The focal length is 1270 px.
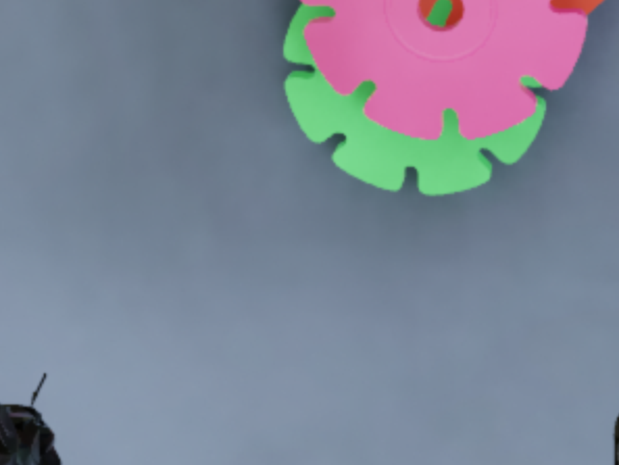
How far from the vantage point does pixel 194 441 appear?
8.16 inches

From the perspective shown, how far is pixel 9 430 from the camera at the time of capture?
9.2cm

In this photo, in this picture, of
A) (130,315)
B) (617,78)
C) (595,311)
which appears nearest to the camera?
(617,78)

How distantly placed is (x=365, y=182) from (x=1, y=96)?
5.2cm

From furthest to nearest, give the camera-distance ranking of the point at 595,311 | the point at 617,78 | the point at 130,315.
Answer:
the point at 130,315, the point at 595,311, the point at 617,78

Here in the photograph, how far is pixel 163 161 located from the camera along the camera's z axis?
0.579 feet

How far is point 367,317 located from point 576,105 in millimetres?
47

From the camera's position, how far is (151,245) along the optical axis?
0.186 meters

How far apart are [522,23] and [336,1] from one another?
0.071 feet

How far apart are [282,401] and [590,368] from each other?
0.048 meters

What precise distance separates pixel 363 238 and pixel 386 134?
1.9 centimetres

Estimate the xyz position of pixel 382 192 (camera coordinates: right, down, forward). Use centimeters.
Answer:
(1.0, -0.5, 17.1)

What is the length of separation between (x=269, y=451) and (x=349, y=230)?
47mm

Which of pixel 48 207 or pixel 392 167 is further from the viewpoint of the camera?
pixel 48 207

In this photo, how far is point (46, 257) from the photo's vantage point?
0.192 metres

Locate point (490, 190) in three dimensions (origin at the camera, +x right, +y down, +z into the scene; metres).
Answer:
(0.024, -0.005, 0.166)

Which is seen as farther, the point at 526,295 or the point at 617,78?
the point at 526,295

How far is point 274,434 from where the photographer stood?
0.663ft

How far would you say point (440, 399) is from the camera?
18.9cm

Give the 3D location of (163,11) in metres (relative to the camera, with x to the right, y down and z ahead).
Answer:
(-0.019, -0.028, 0.163)

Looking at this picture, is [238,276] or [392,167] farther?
[238,276]

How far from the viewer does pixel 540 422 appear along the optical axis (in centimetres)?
18.7

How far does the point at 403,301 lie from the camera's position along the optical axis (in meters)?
0.180
